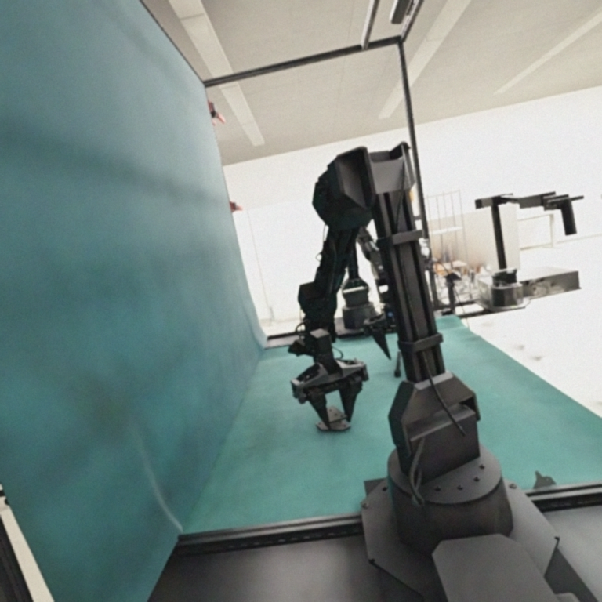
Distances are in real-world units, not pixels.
Operator: What is the direct line distance between pixel x=56, y=417 and pixel x=237, y=314?
Robot: 812 mm
Operator: Camera-to-pixel x=266, y=436 range?
Robot: 752 mm
Operator: Say the depth of pixel x=237, y=314.
Robot: 1185 mm
Operator: Please determine whether pixel x=56, y=417 is closer to the camera than pixel x=68, y=74. (Y/N)
Robot: Y
